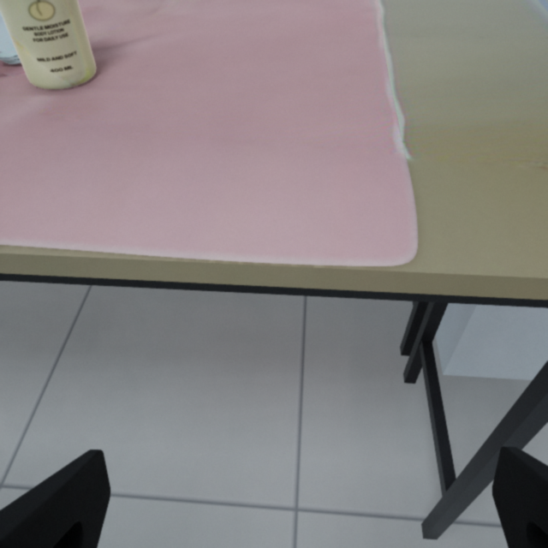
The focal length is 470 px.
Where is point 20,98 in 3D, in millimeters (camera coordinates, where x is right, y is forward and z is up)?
(-261, 484, 182)

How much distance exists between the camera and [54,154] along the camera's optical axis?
1.356 feet

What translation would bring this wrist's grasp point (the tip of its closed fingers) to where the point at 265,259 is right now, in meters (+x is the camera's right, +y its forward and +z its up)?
(-0.011, 0.215, 0.055)

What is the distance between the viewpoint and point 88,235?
13.46 inches

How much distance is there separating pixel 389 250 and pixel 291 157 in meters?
0.132

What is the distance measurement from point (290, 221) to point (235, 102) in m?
0.188

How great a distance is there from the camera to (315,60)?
53.3 centimetres

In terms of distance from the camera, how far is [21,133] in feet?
1.438

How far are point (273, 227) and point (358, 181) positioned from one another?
0.087 m

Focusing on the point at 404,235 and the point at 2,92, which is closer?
the point at 404,235

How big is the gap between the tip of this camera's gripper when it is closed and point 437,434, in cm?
81.1

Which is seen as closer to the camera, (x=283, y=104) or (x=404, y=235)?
(x=404, y=235)

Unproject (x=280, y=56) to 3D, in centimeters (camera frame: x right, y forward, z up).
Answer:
(0.7, 54.2, 25.2)

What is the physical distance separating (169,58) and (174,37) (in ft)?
0.204

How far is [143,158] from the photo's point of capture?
406mm

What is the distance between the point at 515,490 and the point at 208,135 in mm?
390

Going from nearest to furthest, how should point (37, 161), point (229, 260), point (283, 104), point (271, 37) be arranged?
point (229, 260) < point (37, 161) < point (283, 104) < point (271, 37)

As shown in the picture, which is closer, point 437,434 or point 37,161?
point 37,161

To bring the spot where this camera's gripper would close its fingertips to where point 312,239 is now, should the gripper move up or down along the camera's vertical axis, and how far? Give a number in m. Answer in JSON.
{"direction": "up", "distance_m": 0.070}

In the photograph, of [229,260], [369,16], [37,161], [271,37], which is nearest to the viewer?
[229,260]

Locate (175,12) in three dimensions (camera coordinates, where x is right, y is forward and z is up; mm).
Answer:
(-134, 642, 358)

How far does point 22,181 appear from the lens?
38.7 centimetres

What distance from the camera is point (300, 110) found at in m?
0.458

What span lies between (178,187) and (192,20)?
36.2 cm

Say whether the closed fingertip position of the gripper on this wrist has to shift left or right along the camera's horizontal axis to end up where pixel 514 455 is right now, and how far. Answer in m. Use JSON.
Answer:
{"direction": "right", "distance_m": 0.044}

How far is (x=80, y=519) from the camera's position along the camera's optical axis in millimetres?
96

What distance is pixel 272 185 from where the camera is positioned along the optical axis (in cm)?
37.8
